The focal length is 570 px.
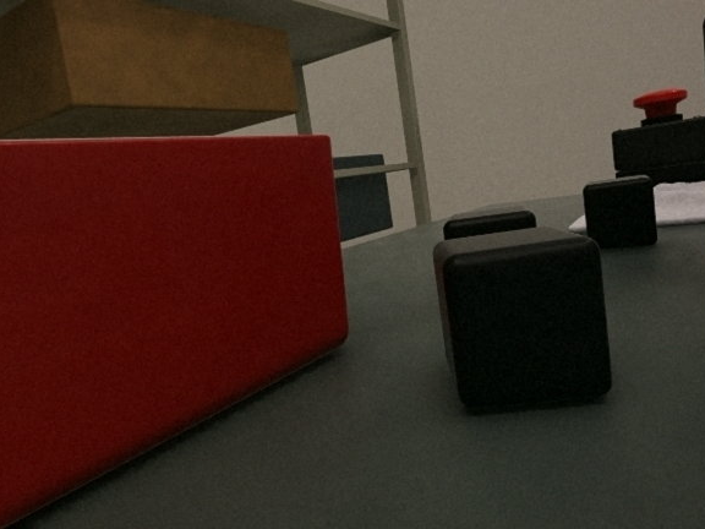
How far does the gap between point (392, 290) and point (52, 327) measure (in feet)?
0.546

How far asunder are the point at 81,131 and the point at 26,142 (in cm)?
123.3

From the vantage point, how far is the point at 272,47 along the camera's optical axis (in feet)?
4.397

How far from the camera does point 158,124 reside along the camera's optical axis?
1.242 m

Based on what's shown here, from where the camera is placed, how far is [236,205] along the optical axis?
0.126 m

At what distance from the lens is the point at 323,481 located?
0.092m

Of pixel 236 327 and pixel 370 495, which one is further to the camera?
pixel 236 327

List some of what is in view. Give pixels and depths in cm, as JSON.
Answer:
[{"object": "small black cube", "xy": [531, 352], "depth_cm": 10.5}]

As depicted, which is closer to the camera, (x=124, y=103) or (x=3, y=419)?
(x=3, y=419)

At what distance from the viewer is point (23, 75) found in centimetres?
99.6

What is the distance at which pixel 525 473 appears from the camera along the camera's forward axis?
8.6cm

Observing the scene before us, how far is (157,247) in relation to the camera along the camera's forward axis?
0.355 feet

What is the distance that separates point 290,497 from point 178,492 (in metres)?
0.021

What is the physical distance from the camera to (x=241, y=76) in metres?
1.252

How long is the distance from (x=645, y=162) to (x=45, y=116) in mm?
945

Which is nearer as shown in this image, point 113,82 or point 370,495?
point 370,495

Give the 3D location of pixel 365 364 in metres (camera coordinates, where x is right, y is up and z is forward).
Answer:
(0.003, -0.026, 0.149)

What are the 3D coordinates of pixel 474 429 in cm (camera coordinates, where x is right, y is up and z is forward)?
(2.2, -2.9, 10.3)
